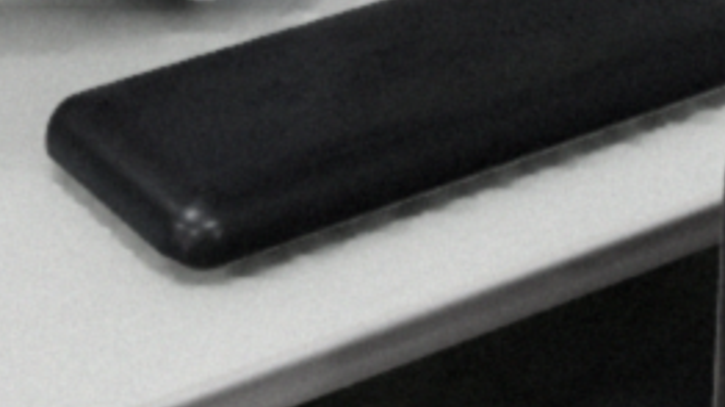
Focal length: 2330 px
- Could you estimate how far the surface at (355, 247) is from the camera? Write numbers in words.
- twenty-three inches
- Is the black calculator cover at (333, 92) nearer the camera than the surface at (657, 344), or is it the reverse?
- the black calculator cover at (333, 92)
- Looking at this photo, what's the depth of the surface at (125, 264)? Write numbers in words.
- twenty-three inches
